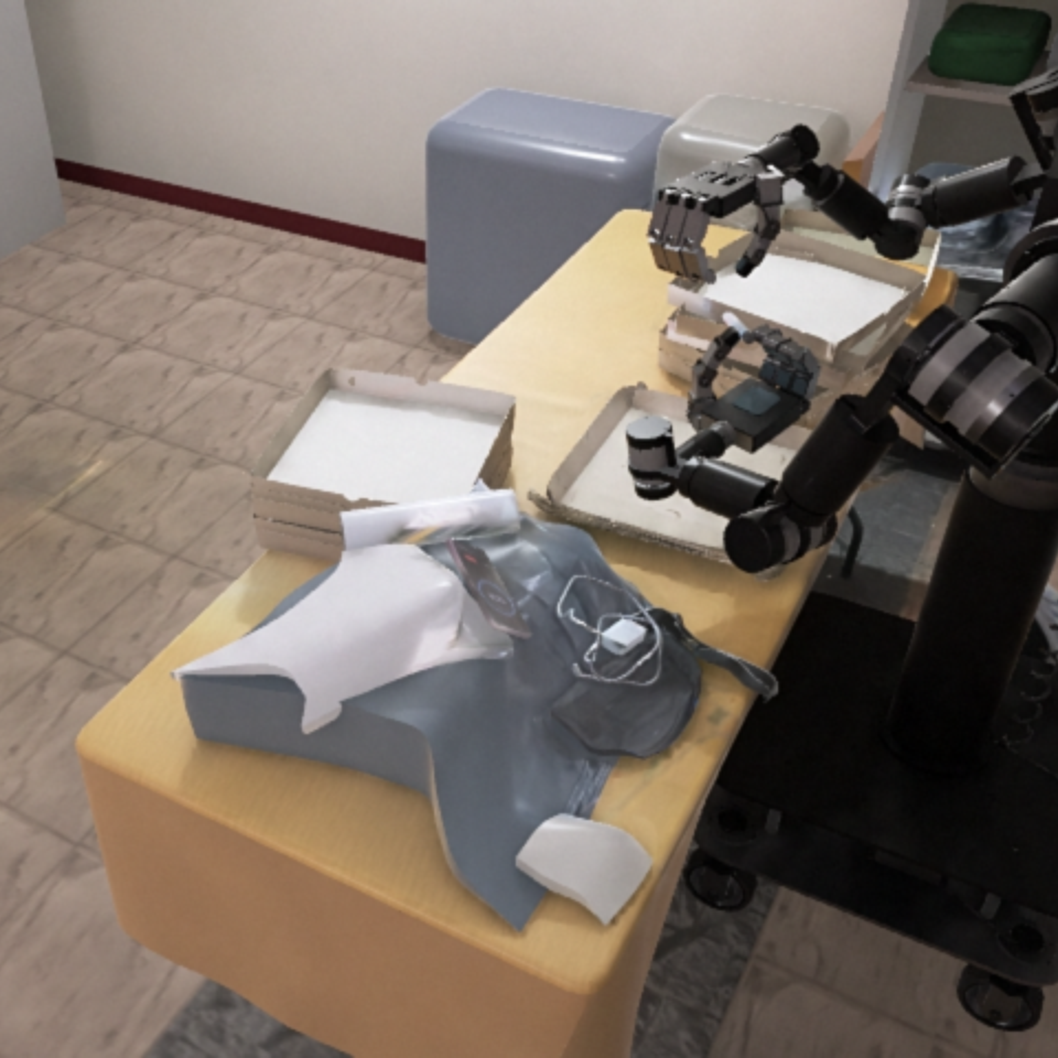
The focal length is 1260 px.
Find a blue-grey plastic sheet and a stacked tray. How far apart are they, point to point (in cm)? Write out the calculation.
Blue-grey plastic sheet: at (461, 728), depth ≈ 156.1 cm
Stacked tray: at (386, 426), depth ≈ 210.7 cm
Offset in the image plane ≈ 42.8 cm
Depth offset = 210.7 - 156.1 = 54.6 cm
Total distance = √(offset in the image plane² + depth offset²) = √(42.8² + 54.6²) = 69.4 cm
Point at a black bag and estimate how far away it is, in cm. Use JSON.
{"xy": [635, 717], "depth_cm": 165.4}
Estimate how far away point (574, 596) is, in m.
1.736
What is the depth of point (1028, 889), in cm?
190.7
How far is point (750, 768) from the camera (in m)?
2.111
